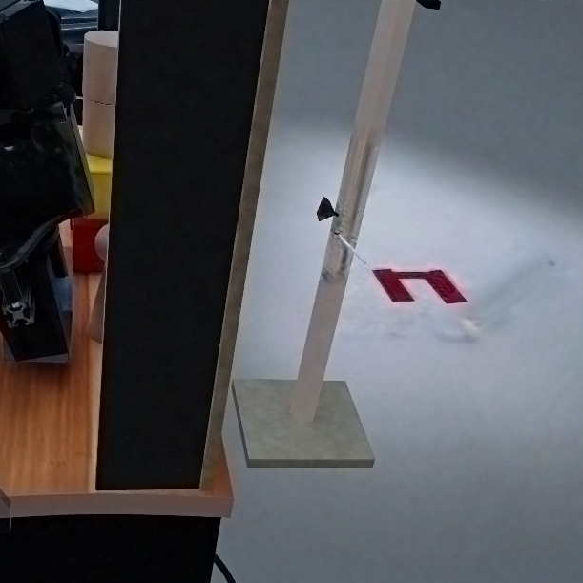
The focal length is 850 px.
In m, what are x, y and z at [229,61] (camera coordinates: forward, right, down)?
(0.252, -0.018, -0.067)

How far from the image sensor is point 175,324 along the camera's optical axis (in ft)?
0.974

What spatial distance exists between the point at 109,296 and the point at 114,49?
7.63 inches

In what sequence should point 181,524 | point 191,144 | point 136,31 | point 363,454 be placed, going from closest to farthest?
point 136,31
point 191,144
point 181,524
point 363,454

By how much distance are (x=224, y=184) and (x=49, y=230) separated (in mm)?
100

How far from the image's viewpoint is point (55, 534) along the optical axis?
1.101 feet

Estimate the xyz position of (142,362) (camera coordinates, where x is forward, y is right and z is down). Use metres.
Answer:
(0.303, -0.054, 0.025)

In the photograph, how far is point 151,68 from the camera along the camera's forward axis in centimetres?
24.9

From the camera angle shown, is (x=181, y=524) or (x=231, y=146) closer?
(x=231, y=146)

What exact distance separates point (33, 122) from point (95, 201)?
13.0 centimetres

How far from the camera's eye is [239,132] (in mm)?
264

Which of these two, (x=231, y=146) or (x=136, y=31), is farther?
(x=231, y=146)

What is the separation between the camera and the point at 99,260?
1.531 ft

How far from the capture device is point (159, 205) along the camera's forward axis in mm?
272

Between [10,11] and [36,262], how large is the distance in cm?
9.6

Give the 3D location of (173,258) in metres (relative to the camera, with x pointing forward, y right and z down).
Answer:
(0.283, -0.040, -0.011)

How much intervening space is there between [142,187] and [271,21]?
64 mm

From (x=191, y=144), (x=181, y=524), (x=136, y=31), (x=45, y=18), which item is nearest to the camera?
(x=136, y=31)

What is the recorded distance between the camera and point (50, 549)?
1.113 ft

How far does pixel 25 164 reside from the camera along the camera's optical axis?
1.089ft

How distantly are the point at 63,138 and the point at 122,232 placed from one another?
0.251ft

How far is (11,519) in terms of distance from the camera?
327 millimetres

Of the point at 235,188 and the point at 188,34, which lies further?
the point at 235,188
